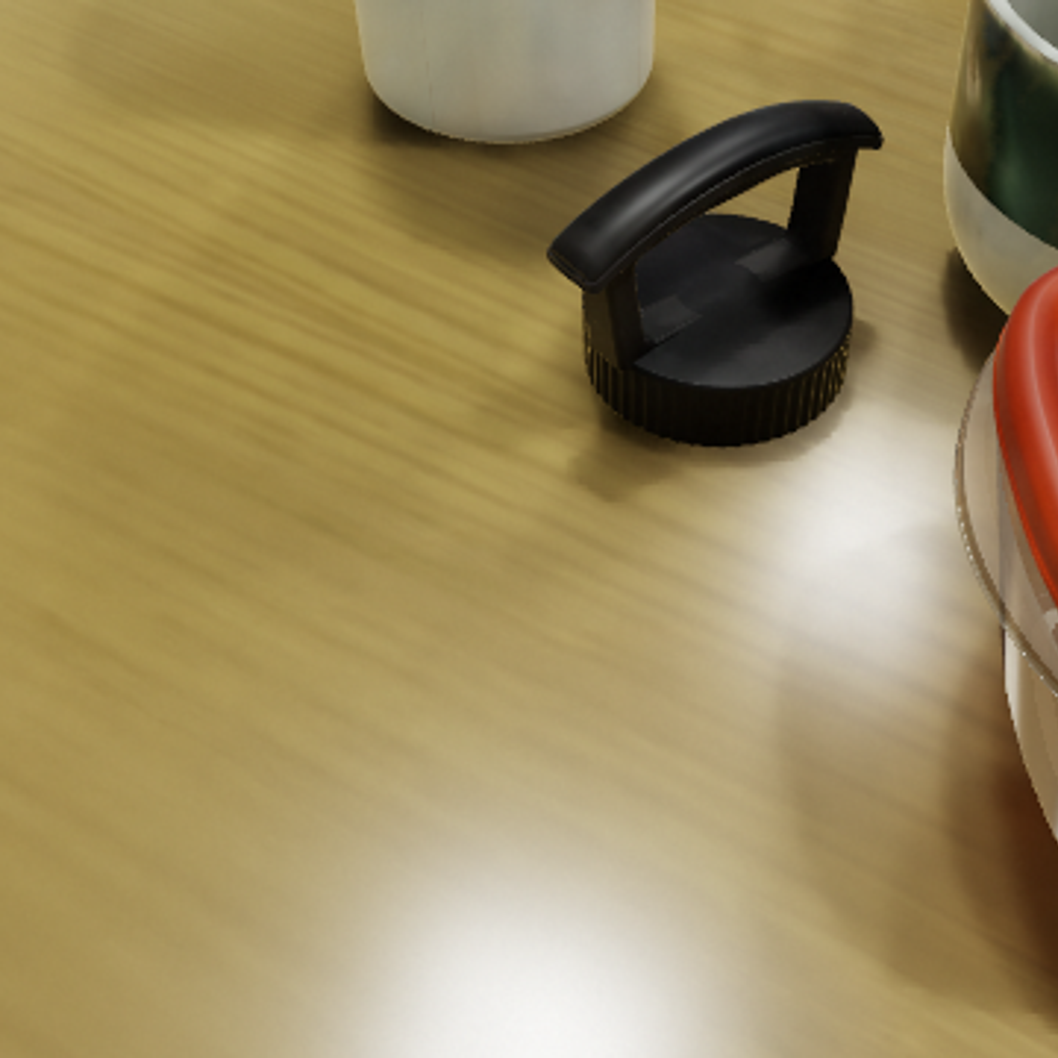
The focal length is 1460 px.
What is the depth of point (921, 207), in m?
0.425
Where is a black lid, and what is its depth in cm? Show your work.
Location: (665, 339)
Endpoints: (694, 135), (795, 431)
Apparent size = sqrt((795 - 694)^2 + (431 - 135)^2) = 313 px
Physical size ≈ 7.6 cm
Distance = focal length * physical size / apparent size = 1460 * 7.6 / 313 = 35.5 cm
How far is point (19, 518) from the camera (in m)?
0.338
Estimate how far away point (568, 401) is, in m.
0.369
